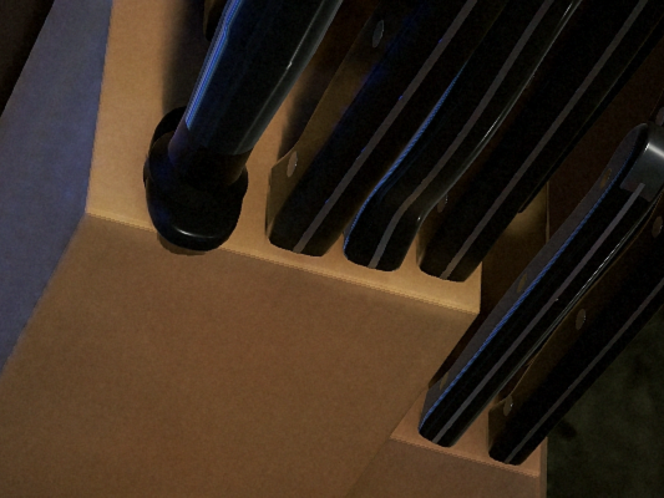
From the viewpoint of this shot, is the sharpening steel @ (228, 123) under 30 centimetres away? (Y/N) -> N.
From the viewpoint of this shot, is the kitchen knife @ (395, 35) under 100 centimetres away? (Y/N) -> Y.
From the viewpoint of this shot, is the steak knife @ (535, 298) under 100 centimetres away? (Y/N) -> Y.
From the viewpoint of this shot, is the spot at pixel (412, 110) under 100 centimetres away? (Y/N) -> Y.
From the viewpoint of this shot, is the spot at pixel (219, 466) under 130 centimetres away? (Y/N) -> Y.
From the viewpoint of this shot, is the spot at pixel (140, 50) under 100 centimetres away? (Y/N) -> Y.
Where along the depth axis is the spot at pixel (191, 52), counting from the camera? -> Approx. 68.1 centimetres.
